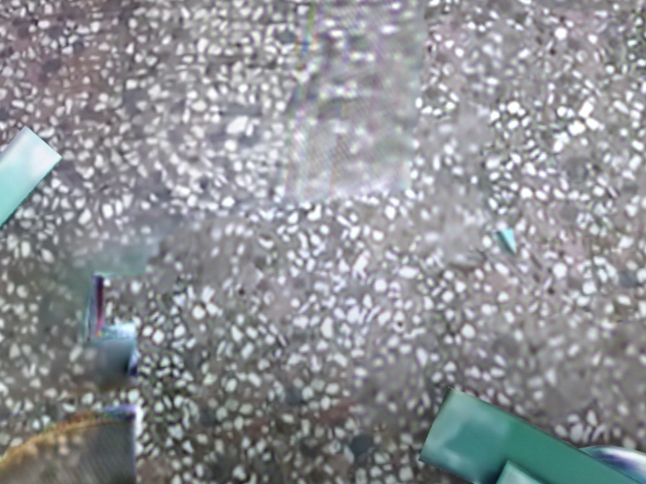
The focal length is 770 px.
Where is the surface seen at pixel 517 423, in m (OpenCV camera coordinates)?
(0.048, 0.045, 0.190)

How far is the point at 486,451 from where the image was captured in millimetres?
190

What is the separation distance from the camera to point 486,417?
0.19 meters

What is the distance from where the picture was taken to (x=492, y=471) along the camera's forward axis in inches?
7.44

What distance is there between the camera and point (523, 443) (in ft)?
0.62

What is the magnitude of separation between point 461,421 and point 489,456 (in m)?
0.01

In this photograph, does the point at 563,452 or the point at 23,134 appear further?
the point at 23,134

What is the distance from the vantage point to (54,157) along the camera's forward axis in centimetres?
24.0

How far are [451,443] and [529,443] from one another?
1.9cm

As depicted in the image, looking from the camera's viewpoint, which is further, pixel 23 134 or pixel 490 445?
pixel 23 134

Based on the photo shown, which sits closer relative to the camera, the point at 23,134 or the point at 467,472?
the point at 467,472

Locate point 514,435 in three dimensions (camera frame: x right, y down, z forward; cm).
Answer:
(4.7, 4.7, 19.0)

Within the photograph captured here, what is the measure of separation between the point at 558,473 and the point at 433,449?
3.0cm

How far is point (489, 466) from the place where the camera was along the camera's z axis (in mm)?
189

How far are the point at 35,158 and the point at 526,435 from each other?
0.17 metres

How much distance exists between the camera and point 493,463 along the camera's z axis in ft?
0.62

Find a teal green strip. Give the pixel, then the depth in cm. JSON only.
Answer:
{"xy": [20, 168], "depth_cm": 24.0}

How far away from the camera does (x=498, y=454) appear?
0.622 feet
